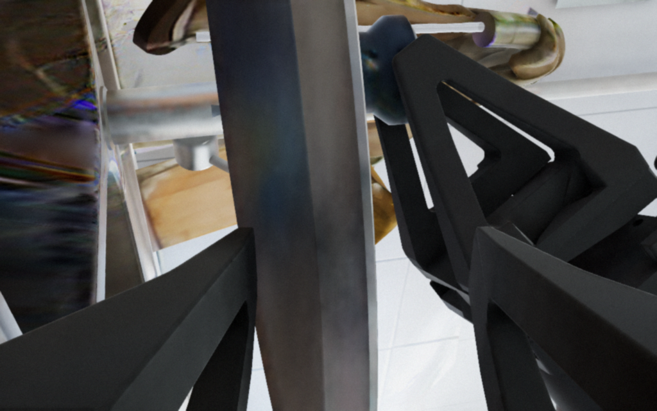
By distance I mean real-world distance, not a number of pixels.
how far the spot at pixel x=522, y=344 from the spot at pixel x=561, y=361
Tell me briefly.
About 0.031 m, straight-line.
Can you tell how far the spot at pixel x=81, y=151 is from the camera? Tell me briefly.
0.534 m.
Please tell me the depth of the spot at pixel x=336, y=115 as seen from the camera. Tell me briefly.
Approximately 0.094 m.
